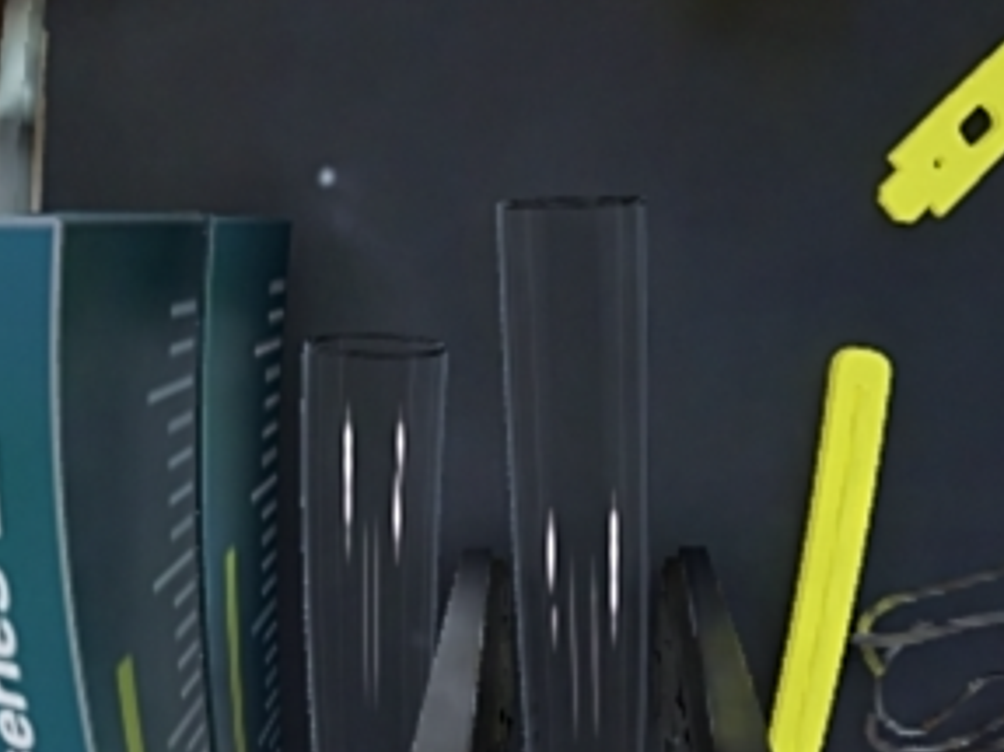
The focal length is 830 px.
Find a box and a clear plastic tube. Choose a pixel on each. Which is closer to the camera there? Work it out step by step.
Box: pixel (36, 473), depth ≈ 5.9 cm
Clear plastic tube: pixel (592, 491), depth ≈ 10.1 cm
Depths: 5.9 < 10.1
Closer to the camera: box
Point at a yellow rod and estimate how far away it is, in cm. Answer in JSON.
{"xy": [830, 557], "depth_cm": 11.8}
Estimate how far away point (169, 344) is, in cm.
7.7
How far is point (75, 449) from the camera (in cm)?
6.1
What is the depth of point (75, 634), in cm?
6.4
